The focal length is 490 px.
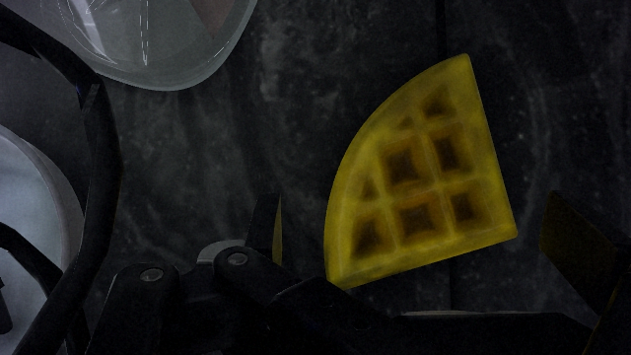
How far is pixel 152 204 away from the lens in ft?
0.774

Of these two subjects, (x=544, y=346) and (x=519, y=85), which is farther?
(x=519, y=85)

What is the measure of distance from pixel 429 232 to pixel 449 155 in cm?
3.4

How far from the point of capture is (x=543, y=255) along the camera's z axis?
0.232m

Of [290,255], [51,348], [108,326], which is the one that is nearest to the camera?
[51,348]

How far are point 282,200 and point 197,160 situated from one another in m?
0.045

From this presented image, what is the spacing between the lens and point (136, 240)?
23.4 centimetres

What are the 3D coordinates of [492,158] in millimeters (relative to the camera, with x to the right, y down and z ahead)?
(71, -8, 198)

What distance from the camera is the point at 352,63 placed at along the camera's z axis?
0.240m

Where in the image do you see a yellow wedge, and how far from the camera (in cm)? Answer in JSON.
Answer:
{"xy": [409, 209], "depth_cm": 20.6}

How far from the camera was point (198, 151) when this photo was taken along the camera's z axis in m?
0.238

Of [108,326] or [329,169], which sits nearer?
[108,326]

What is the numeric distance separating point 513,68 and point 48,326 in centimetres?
22.7

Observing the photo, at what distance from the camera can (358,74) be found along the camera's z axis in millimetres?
240

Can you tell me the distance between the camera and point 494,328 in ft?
0.316

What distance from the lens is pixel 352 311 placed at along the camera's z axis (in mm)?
91

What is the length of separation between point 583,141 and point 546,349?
0.574 ft

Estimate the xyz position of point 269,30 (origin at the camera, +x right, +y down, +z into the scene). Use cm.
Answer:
(-2.2, -7.2, 24.2)
